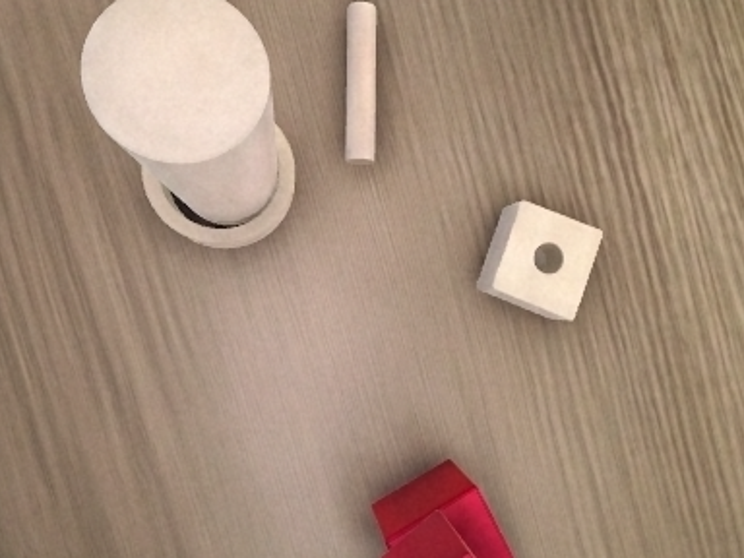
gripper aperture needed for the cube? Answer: 3.2 cm
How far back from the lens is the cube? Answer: 20.4 cm
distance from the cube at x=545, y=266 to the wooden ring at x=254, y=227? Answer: 9.4 cm
